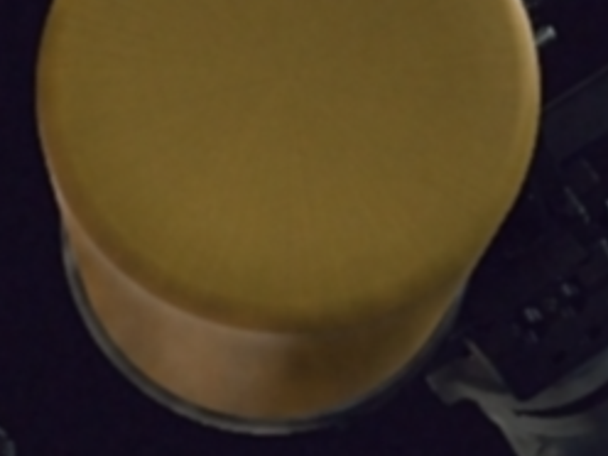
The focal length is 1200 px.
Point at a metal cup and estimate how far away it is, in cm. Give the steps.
Pixel: (212, 128)
Opposite edges: (46, 25), (490, 242)
Span in pixels = √((490 − 46)² + (242 − 25)²) = 494 px
Physical span ≈ 5.7 cm
Depth = focal length × physical span ÷ span in pixels = 1200 × 5.7 ÷ 494 = 13.8 cm
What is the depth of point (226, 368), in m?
0.170
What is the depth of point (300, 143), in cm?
13.7
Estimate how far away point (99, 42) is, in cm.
14.0
